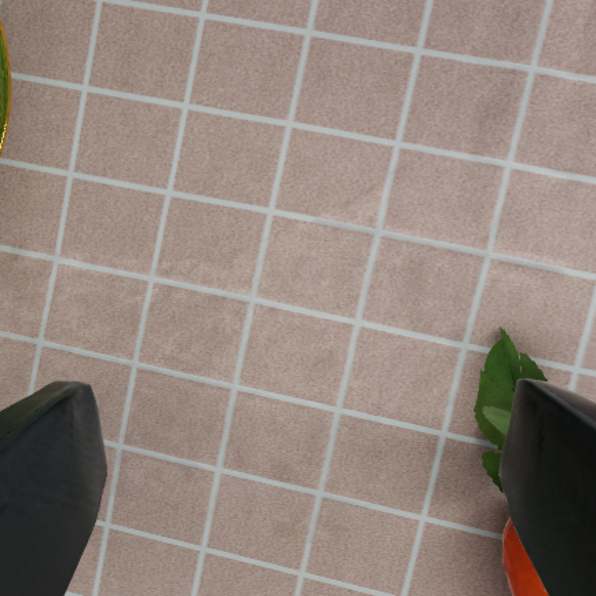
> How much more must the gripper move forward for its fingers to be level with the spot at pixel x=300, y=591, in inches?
4.0 in from the fingertips.
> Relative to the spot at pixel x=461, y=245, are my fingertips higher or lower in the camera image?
The fingertips are lower in the camera image.
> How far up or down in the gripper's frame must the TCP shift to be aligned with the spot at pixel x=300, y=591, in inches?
Move the gripper 6.2 in down.
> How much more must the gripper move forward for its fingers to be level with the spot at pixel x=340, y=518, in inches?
4.4 in from the fingertips.
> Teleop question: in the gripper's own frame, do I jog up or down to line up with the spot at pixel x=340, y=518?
It's down.
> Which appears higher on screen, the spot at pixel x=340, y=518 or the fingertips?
In the picture, the fingertips appear higher than the spot at pixel x=340, y=518.
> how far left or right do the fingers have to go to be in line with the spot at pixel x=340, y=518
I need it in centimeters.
2.3 cm to the right, more or less.
